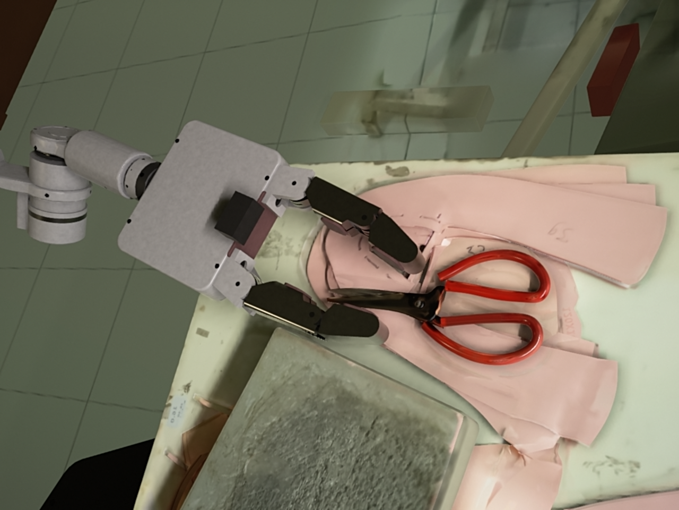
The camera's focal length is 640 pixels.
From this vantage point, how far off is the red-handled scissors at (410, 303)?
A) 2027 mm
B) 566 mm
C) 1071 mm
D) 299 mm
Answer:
B
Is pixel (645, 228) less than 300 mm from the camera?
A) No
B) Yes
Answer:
A
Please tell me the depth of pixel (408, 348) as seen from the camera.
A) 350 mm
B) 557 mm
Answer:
B
